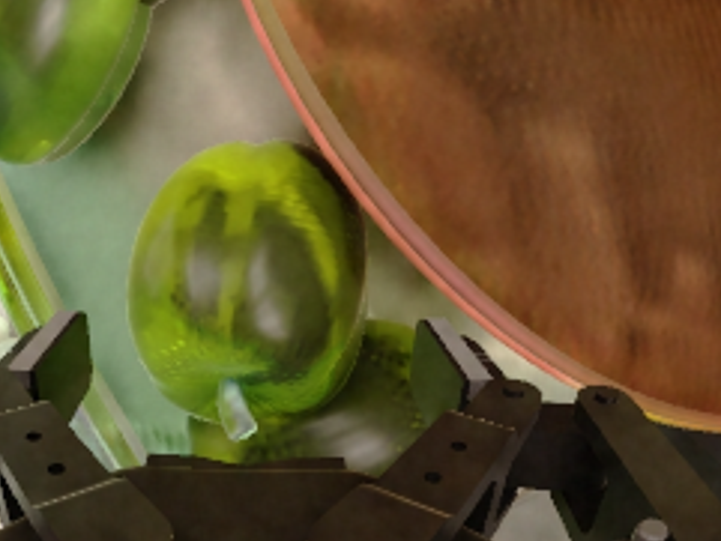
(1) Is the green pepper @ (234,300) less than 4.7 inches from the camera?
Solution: no
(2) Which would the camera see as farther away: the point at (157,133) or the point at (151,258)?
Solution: point at (157,133)
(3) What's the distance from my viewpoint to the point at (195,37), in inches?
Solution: 9.3
